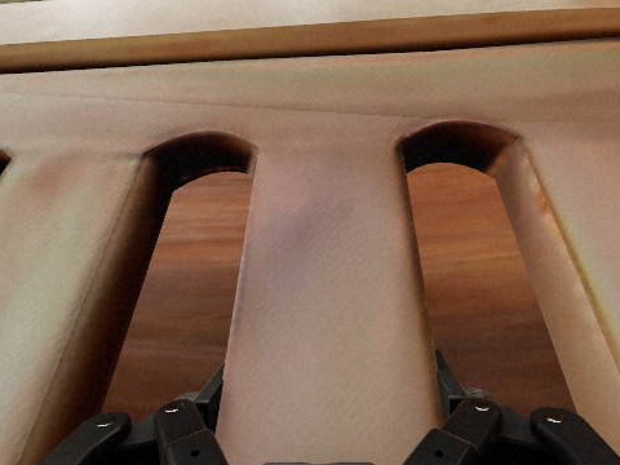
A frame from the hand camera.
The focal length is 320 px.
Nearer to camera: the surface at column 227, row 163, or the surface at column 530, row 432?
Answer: In the depth comparison of the surface at column 227, row 163 and the surface at column 530, row 432, the closer one is the surface at column 530, row 432.
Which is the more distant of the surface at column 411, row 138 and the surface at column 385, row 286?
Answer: In terms of distance to the camera, between the surface at column 411, row 138 and the surface at column 385, row 286 the larger belongs to the surface at column 411, row 138.
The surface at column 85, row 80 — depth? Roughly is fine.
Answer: From the viewpoint of this photo, the surface at column 85, row 80 is 25 cm away.
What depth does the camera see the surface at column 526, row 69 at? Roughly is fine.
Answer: Seen from the camera, the surface at column 526, row 69 lies at a depth of 20 cm.
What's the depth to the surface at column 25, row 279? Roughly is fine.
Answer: In camera coordinates, the surface at column 25, row 279 has a depth of 16 cm.
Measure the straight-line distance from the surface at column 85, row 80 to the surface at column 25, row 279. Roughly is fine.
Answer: The surface at column 85, row 80 and the surface at column 25, row 279 sit about 16 cm from each other.
